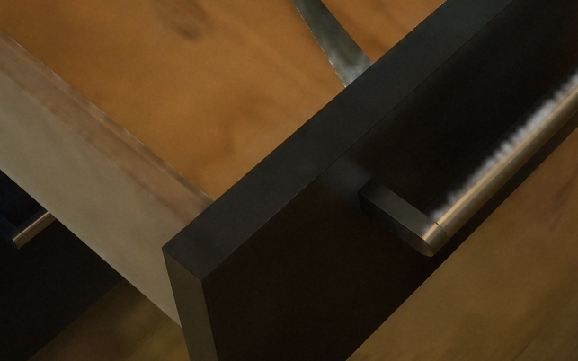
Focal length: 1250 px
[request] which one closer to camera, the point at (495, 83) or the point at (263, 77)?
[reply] The point at (495, 83).
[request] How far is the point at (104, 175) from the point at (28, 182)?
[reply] Around 9.9 centimeters.
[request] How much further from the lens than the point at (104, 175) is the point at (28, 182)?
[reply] Around 8.8 centimeters.
